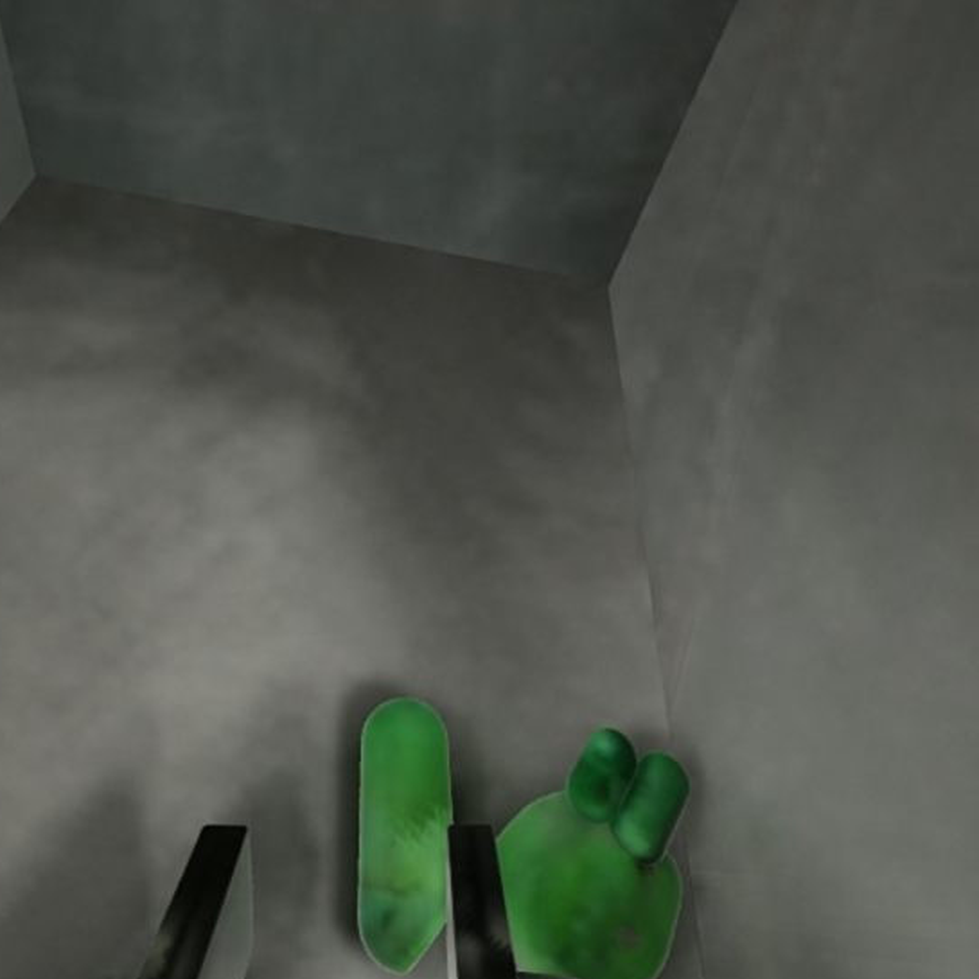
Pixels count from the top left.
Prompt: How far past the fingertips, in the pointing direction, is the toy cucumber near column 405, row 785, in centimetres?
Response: Approx. 4.1 cm.

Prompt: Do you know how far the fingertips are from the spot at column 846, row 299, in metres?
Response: About 0.146 m.

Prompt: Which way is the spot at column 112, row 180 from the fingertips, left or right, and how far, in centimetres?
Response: 10.9 cm to the left.

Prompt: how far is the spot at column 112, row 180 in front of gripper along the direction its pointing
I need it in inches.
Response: 8.1 in.

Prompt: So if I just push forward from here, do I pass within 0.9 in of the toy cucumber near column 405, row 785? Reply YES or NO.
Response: YES

